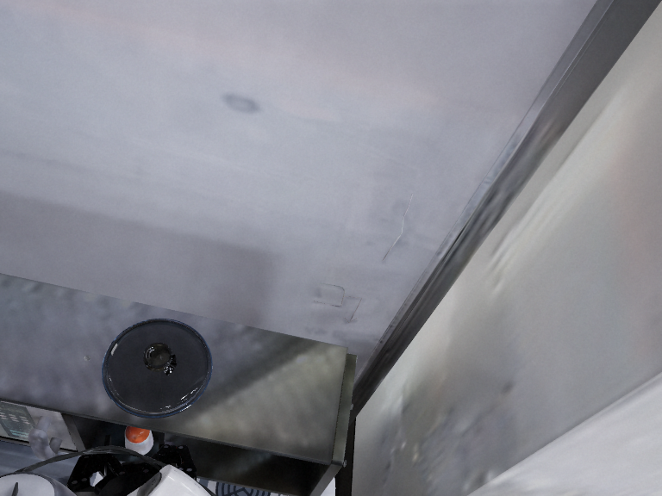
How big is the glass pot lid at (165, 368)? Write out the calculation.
Real size ≈ 12.2 cm
Edges: (101, 368), (211, 368)
Size in the image = 211 − 101 = 110 px
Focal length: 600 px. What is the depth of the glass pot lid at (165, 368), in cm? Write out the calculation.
Depth = focal length × real size / size in the image = 600 × 12.2 / 110 = 66.5 cm
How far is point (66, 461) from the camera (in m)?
0.957
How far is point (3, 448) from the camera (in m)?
0.949
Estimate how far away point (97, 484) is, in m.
0.667
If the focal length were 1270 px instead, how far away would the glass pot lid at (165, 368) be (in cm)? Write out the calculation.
Depth = focal length × real size / size in the image = 1270 × 12.2 / 110 = 140.9 cm
